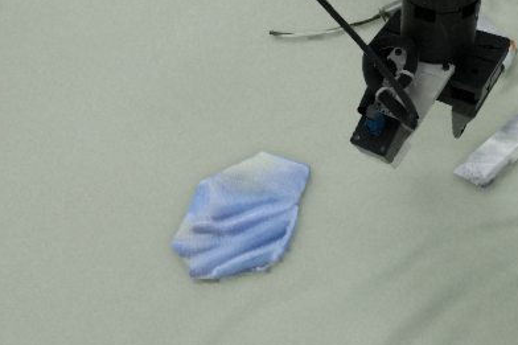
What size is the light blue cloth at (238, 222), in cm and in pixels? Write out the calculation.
Actual span ≈ 15.3 cm
Edges: (214, 278), (270, 153)
Span in pixels = sqrt((270 - 214)^2 + (278 - 153)^2) = 137 px
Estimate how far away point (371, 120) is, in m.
0.344
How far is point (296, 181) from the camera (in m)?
0.527
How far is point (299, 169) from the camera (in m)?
0.535
